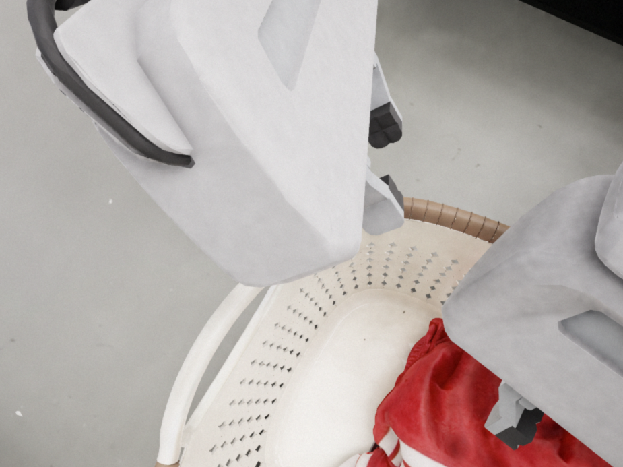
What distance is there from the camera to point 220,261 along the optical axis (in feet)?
0.377

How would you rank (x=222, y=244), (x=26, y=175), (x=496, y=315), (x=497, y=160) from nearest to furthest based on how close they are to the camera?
(x=222, y=244) < (x=496, y=315) < (x=497, y=160) < (x=26, y=175)

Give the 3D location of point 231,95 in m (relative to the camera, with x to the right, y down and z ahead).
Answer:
(-0.016, -0.027, 0.087)

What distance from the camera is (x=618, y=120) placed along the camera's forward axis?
38.6 centimetres

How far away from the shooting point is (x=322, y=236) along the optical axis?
10.4 centimetres

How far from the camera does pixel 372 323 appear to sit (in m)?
0.352

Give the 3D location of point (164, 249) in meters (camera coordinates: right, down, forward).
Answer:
(-0.131, 0.014, 0.395)

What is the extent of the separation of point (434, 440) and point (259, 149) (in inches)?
8.61

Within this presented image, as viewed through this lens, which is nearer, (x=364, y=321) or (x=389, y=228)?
(x=389, y=228)

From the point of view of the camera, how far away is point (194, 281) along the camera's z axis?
38.5 centimetres

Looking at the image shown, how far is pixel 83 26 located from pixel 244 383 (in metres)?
0.222

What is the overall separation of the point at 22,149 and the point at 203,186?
1.423ft

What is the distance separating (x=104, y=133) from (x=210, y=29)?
3.3cm

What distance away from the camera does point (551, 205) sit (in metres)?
0.141

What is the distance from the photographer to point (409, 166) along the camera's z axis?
0.394m

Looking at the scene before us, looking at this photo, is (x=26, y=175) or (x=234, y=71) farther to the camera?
(x=26, y=175)

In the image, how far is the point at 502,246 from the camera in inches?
5.90

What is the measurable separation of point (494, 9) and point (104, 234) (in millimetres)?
427

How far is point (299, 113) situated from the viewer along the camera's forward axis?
10.9 cm

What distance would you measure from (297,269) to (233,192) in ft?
0.089

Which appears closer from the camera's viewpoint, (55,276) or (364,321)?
(364,321)

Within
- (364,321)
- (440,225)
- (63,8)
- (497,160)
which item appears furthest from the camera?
(497,160)

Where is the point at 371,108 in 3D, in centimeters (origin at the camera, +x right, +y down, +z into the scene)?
(3.1, -6.4, 22.5)
